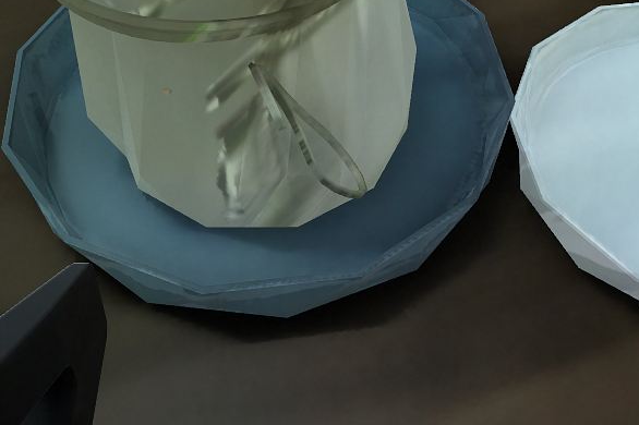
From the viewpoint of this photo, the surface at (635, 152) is 23.3 centimetres away.
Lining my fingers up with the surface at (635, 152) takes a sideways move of 7.2 centimetres right.
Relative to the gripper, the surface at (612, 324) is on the right.
